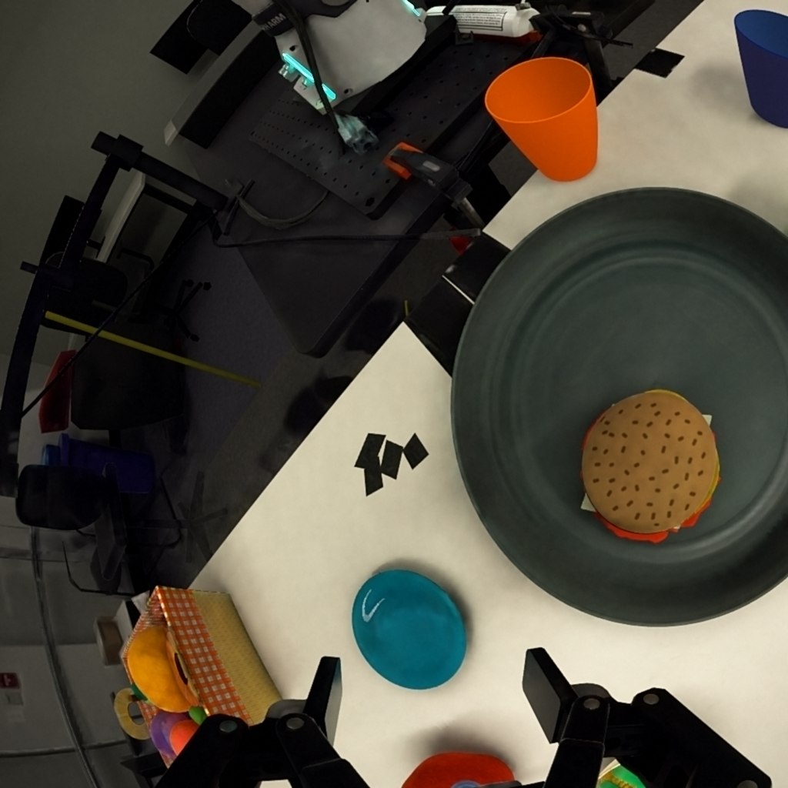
For the next grasp on point (472, 619), shift left or shift right? Tell me briefly.
Answer: Right.
In the gripper frame, how far must I translate up or down so I'm aligned with the orange cup @ (526, 108)? Tell me briefly.
Answer: 34.0 centimeters up in the wrist view.
How far should the hand move laterally to line up with the orange cup @ (526, 108)? Tell me briefly.
Answer: 8.9 centimeters to the right, approximately.
What lateral correction lines the TCP up with point (270, 700)? Tell me briefly.
Answer: That's 14.3 centimeters to the left.
Is point (740, 307) left or right of the robot hand? Tell me briefly.
Answer: I'd say right.
